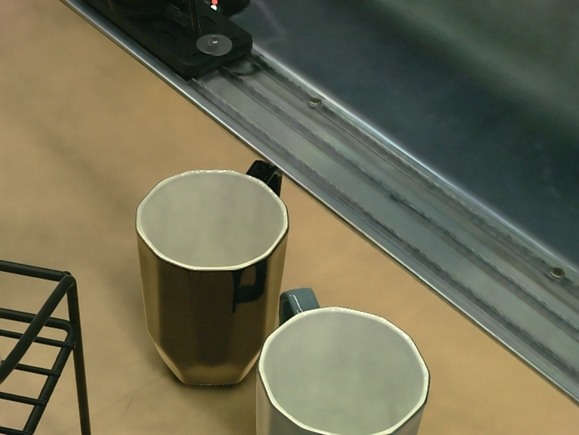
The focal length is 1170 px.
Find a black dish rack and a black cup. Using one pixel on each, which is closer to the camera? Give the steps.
Black dish rack: at (75, 344), depth ≈ 52.7 cm
Black cup: at (200, 232), depth ≈ 69.7 cm
Depths: 52.7 < 69.7
Answer: black dish rack
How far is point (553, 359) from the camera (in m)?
0.741
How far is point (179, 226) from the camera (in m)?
0.687
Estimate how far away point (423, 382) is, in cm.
56.3
